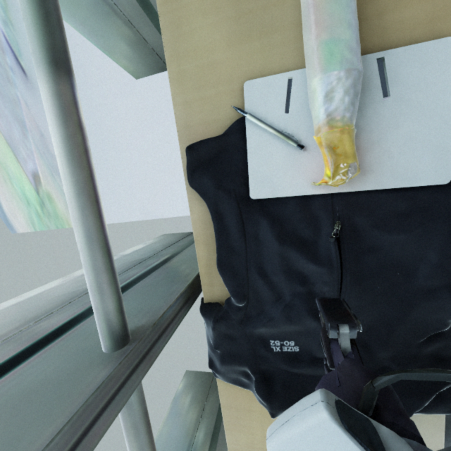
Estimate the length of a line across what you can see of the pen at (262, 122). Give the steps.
Real span: about 13.8 cm
Endpoints: (234, 106), (304, 147)
Apparent span = sqrt((304 - 234)^2 + (147 - 106)^2) = 81 px
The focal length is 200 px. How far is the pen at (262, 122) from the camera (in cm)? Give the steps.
Depth = focal length * real span / apparent span = 200 * 13.8 / 81 = 34.1 cm
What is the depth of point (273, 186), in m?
0.357
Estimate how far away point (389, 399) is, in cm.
16.7
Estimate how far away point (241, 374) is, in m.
0.436
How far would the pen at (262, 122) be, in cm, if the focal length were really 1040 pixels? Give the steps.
Depth = focal length * real span / apparent span = 1040 * 13.8 / 81 = 177.2 cm
